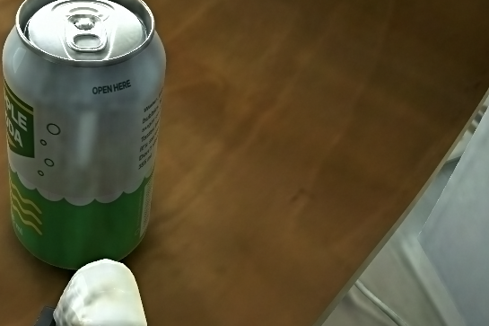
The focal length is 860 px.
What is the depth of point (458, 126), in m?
0.448
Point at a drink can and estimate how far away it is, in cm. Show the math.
Position in the image: (63, 31)
Endpoints: (6, 125), (159, 125)
Size in the image = 159 - 6 = 153 px
Physical size ≈ 6.3 cm
Distance = focal length × physical size / size in the image = 860 × 6.3 / 153 = 35.4 cm
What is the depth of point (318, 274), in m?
0.403
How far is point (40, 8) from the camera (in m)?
0.346
